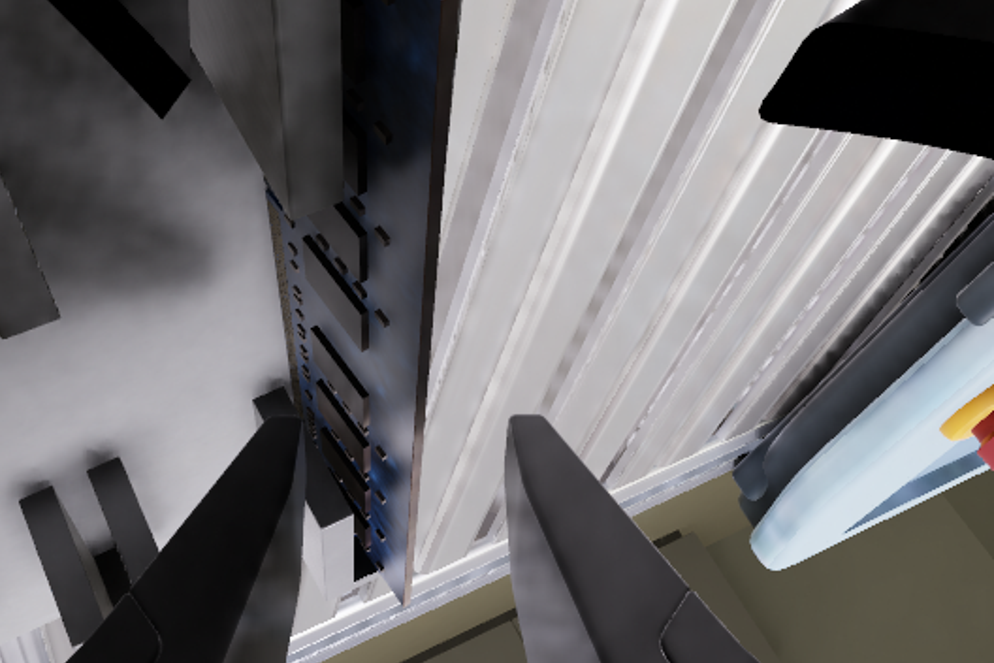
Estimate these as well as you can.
Q: How far forward must the end effector still travel before its fingertips come level with the touchscreen control panel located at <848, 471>? Round it. Say it as you would aloud.
A: Twelve centimetres.
Q: teleop check: sideways distance from claw to the touchscreen control panel? Round it. Say it as you would aloud.
A: Twelve centimetres to the right.
Q: From fingertips to pixel <593, 25>, what's the distance? Round it. Say it as you would aloud.
A: Six centimetres.
Q: Give the horizontal offset in the image from the fingertips to pixel <486, 434>. Round it. Say it as you would aloud.
A: Two centimetres to the right.
Q: Say whether pixel <868, 221> is left of the gripper. Return a boolean.
A: False
